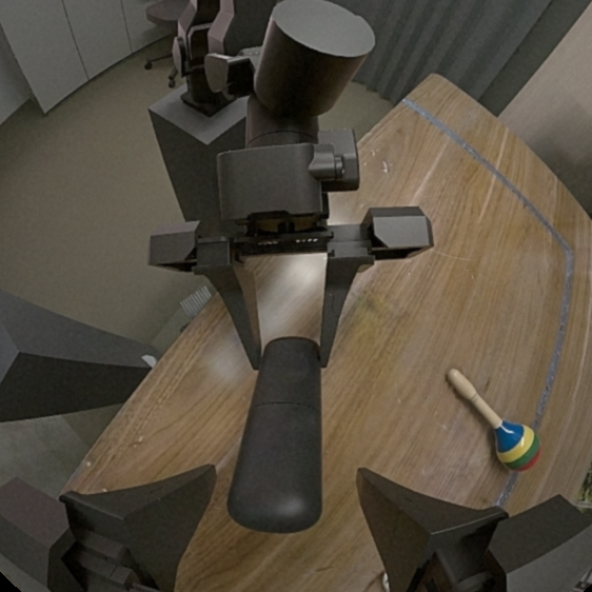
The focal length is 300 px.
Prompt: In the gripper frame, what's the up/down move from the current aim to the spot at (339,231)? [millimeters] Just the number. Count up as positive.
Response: 127

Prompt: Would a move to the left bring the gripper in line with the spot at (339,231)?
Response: No.

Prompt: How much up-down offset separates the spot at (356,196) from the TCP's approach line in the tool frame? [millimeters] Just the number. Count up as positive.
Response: 196

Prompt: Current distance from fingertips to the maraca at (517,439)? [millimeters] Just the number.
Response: 309

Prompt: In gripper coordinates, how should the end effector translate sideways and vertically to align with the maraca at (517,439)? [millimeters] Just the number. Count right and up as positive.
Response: 264, -100

